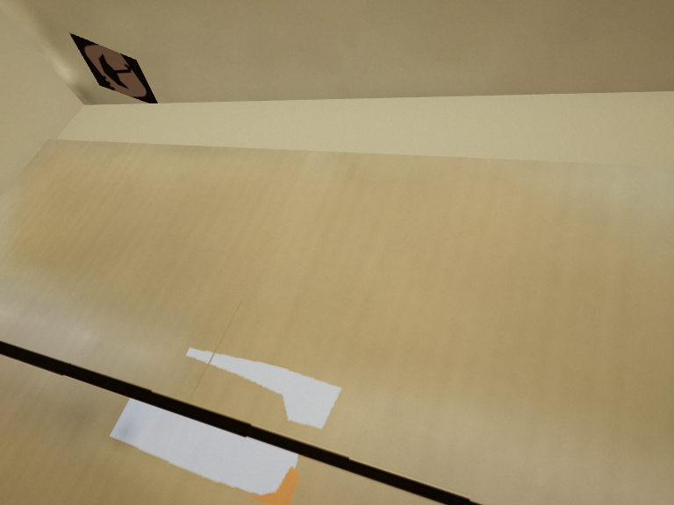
nearest to cam (the spot at (488, 5)|the spot at (621, 354)):
the spot at (621, 354)
the spot at (271, 252) vs the spot at (548, 444) farther:
the spot at (271, 252)
depth diff the spot at (198, 307) - the spot at (445, 366):
47 millimetres
